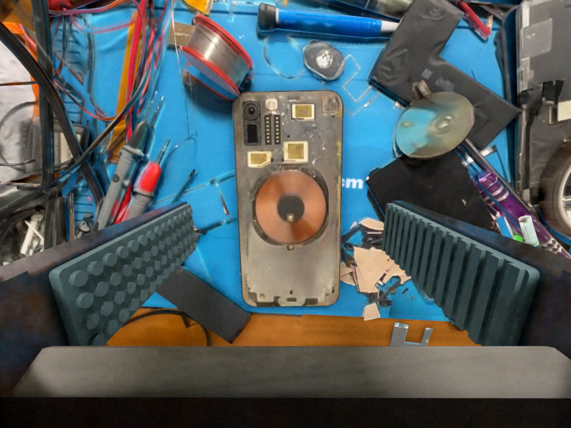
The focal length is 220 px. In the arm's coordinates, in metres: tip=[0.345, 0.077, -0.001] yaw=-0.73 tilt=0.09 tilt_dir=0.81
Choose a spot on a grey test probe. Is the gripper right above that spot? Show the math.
Grey test probe: at (148, 187)
Spot straight below the gripper: (288, 207)
Offset right in the picture ≈ -0.096 m
Offset up in the picture ≈ 0.015 m
Picture right, in the arm's axes = (cos(yaw), sin(yaw)) = (cos(-0.73), sin(-0.73)) = (0.745, -0.667)
Picture up, in the arm's axes = (-sin(yaw), cos(yaw)) = (0.667, 0.745)
Move = offset right × picture right + offset up × picture up = -0.096 × (0.745, -0.667) + 0.015 × (0.667, 0.745) = (-0.062, 0.075) m
New position = tip + move = (0.345, 0.077) + (-0.062, 0.075) = (0.283, 0.152) m
Distance to move = √((-0.062)² + 0.075²) = 0.097 m
Lined up (within 0.02 m)? 0.097 ≥ 0.02, so no
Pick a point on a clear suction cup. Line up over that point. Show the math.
Clear suction cup: at (432, 129)
Spot straight below the gripper: (288, 207)
Offset right in the picture ≈ 0.090 m
Offset up in the picture ≈ 0.050 m
Picture right, in the arm's axes = (cos(yaw), sin(yaw)) = (cos(-0.73), sin(-0.73)) = (0.745, -0.667)
Picture up, in the arm's axes = (-sin(yaw), cos(yaw)) = (0.667, 0.745)
Move = offset right × picture right + offset up × picture up = 0.090 × (0.745, -0.667) + 0.050 × (0.667, 0.745) = (0.100, -0.023) m
New position = tip + move = (0.345, 0.077) + (0.100, -0.023) = (0.445, 0.054) m
Distance to move = √(0.100² + (-0.023)²) = 0.103 m
Lined up already (within 0.02 m)? 0.103 ≥ 0.02, so no
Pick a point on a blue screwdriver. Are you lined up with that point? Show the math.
Blue screwdriver: at (305, 22)
Spot straight below the gripper: (288, 207)
Offset right in the picture ≈ 0.011 m
Offset up in the picture ≈ 0.114 m
Picture right, in the arm's axes = (cos(yaw), sin(yaw)) = (cos(-0.73), sin(-0.73)) = (0.745, -0.667)
Picture up, in the arm's axes = (-sin(yaw), cos(yaw)) = (0.667, 0.745)
Move = offset right × picture right + offset up × picture up = 0.011 × (0.745, -0.667) + 0.114 × (0.667, 0.745) = (0.084, 0.078) m
New position = tip + move = (0.345, 0.077) + (0.084, 0.078) = (0.429, 0.155) m
Distance to move = √(0.084² + 0.078²) = 0.115 m
Lined up (within 0.02 m)? 0.115 ≥ 0.02, so no
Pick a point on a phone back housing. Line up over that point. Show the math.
Phone back housing: at (276, 235)
Spot straight below the gripper: (288, 207)
Offset right in the picture ≈ -0.009 m
Offset up in the picture ≈ -0.020 m
Picture right, in the arm's axes = (cos(yaw), sin(yaw)) = (cos(-0.73), sin(-0.73)) = (0.745, -0.667)
Picture up, in the arm's axes = (-sin(yaw), cos(yaw)) = (0.667, 0.745)
Move = offset right × picture right + offset up × picture up = -0.009 × (0.745, -0.667) + (-0.020) × (0.667, 0.745) = (-0.020, -0.009) m
New position = tip + move = (0.345, 0.077) + (-0.020, -0.009) = (0.325, 0.068) m
Distance to move = √((-0.020)² + (-0.009)²) = 0.022 m
Lined up already (within 0.02 m)? 0.022 ≥ 0.02, so no
